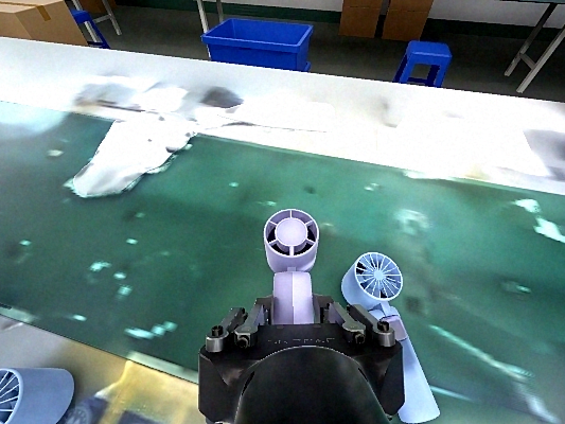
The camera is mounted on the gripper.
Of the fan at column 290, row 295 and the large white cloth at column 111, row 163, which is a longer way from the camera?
In this photo, of the fan at column 290, row 295 and the large white cloth at column 111, row 163, the more distant one is the large white cloth.
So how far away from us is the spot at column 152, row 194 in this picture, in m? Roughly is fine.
The z-distance from the camera to the spot at column 152, row 194 is 0.42 metres.
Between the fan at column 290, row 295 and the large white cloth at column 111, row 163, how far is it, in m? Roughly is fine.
In the real scene, the large white cloth at column 111, row 163 and the fan at column 290, row 295 are separated by 0.43 metres, point to point.
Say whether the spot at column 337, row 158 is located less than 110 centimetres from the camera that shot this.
Yes
